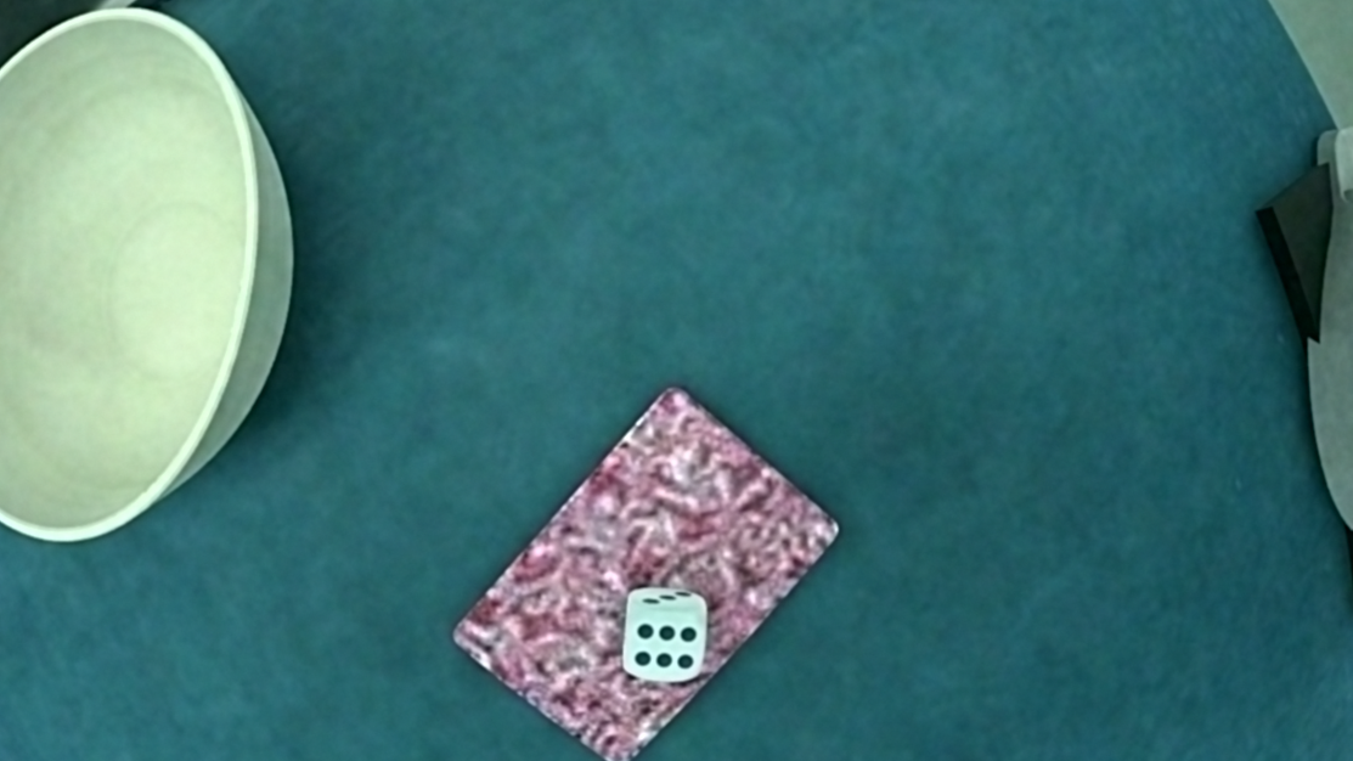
Width of the white die please. -> about 1.8 cm
From this vantage point, how far off is the white die? -> about 15.0 cm
What's the range from the camera to the pink card seen at (x=689, y=494)? -> about 16.8 cm
